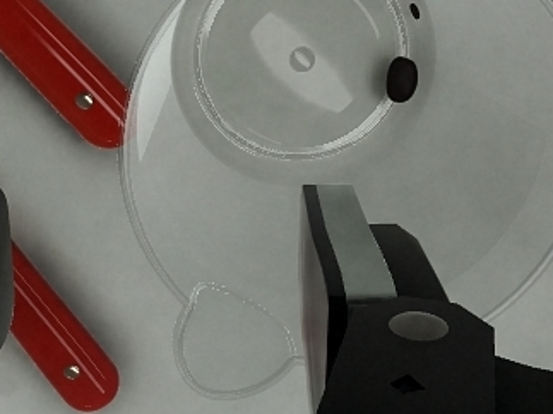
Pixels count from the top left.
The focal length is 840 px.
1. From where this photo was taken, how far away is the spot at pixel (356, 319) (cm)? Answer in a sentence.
It's 7.3 centimeters away.
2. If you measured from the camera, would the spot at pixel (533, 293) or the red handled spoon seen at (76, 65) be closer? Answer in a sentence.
Pretty sure it's the red handled spoon seen at (76, 65).
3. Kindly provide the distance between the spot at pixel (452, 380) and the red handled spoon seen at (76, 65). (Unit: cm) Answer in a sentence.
I'd say 16.4 centimeters.
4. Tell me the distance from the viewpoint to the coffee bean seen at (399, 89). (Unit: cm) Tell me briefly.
22.0 centimeters from the camera.
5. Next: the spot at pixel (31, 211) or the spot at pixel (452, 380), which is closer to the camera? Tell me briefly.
Looks like the spot at pixel (452, 380).
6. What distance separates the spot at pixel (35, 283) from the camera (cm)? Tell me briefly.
Somewhere near 23.1 centimeters.
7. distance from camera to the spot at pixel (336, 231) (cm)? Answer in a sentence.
That's 9.4 centimeters.
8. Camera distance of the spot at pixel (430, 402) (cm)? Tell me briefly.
Looks like 6.2 centimeters.
